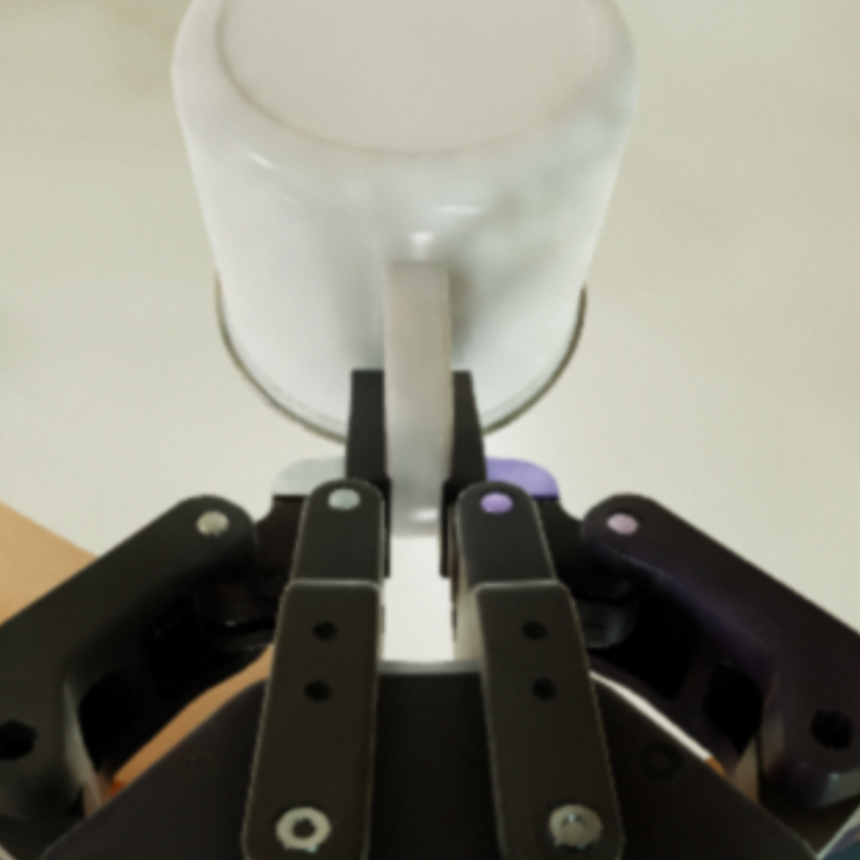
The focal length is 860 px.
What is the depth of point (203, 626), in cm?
12.2
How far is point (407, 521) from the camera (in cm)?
14.0
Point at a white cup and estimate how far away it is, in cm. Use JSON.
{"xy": [407, 95], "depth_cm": 13.7}
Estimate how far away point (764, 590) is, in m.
0.104
